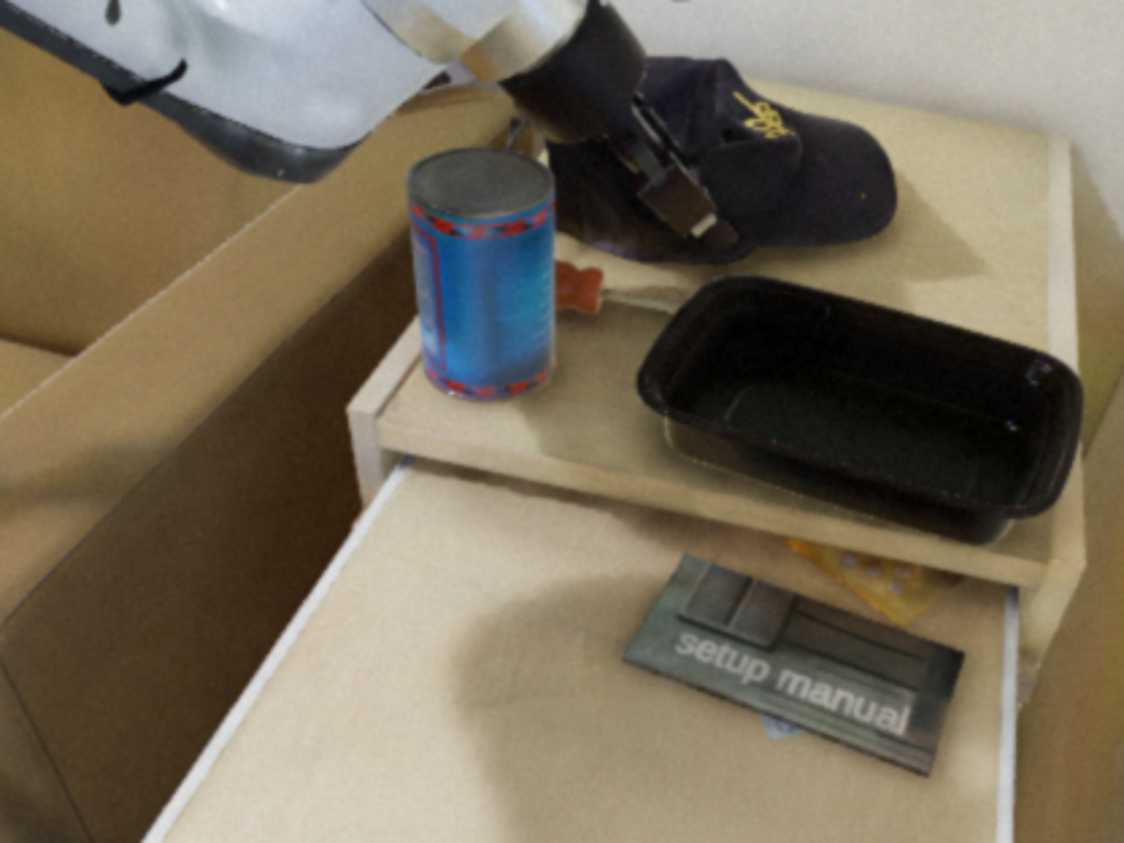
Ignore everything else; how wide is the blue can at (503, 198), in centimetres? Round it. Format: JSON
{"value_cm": 7}
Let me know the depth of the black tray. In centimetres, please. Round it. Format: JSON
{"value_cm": 62}
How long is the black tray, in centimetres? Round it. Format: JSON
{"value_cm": 22}
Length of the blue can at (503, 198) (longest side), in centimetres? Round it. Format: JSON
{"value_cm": 13}
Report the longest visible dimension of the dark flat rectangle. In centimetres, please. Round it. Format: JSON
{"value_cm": 15}
